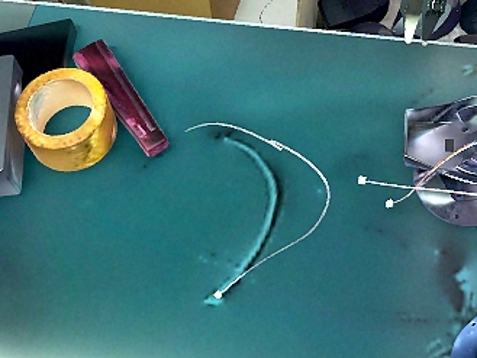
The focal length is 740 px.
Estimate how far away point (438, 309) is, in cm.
76.4
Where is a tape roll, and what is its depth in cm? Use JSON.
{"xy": [60, 157], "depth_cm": 86.7}
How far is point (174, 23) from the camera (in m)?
0.978
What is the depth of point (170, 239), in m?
0.842
